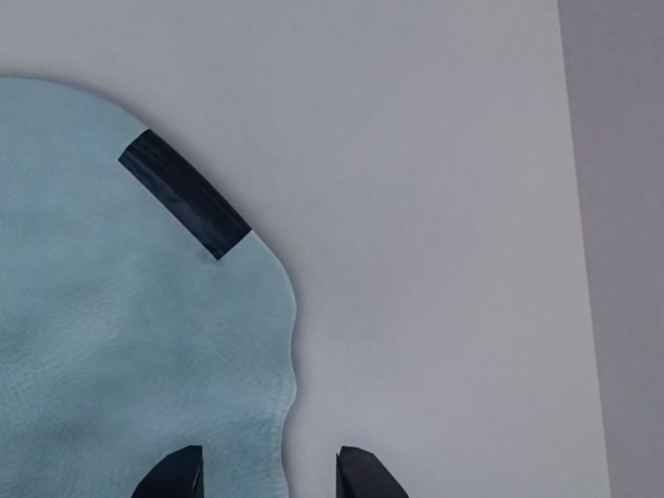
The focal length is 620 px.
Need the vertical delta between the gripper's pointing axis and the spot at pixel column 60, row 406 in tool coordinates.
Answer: up by 1.3 centimeters
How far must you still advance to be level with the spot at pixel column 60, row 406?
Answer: around 3.0 centimeters
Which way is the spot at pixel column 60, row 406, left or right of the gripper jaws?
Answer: left
